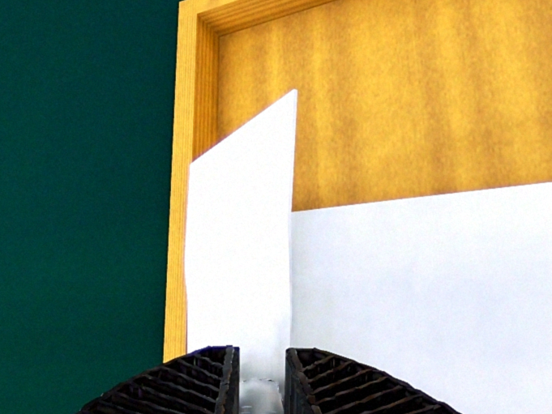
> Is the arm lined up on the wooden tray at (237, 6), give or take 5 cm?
No
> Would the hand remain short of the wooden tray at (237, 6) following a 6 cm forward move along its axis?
Yes
